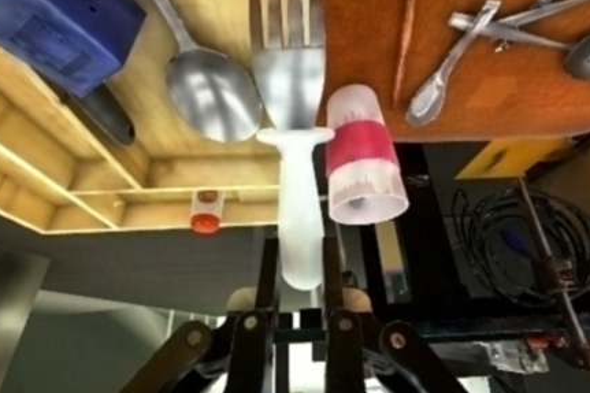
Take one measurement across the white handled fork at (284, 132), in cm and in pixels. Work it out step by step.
Real span ≈ 3.1 cm
Opposite edges: (256, 134), (331, 129)
Span in the image = sqrt((331 - 256)^2 + (134 - 129)^2) = 75 px
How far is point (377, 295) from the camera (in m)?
1.21
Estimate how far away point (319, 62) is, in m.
0.09
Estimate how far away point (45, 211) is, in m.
0.30
